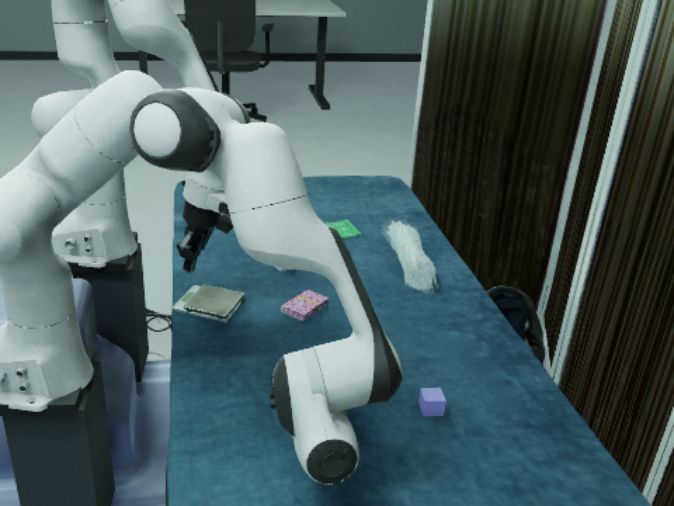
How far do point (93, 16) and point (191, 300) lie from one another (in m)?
0.620

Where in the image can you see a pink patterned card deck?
(301, 309)

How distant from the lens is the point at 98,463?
1.305m

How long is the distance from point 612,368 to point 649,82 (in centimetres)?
66.2

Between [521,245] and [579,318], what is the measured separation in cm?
57.6

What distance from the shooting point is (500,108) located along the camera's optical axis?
220.9cm

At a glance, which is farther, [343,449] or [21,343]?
[21,343]

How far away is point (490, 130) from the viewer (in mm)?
2243

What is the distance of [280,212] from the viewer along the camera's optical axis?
35.79 inches

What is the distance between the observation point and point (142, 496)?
1.475m

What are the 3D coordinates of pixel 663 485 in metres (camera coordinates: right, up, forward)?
(0.657, -0.469, 1.449)

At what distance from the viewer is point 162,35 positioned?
51.35 inches

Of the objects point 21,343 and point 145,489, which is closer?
point 21,343

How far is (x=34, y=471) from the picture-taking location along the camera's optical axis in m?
1.240

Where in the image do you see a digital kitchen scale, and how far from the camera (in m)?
[222,307], 1.470 m

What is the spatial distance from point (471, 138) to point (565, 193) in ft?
1.180

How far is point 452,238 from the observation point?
243.2 centimetres

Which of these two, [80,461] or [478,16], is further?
[478,16]

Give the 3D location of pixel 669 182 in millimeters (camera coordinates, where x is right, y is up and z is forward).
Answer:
(684, 146, 1482)
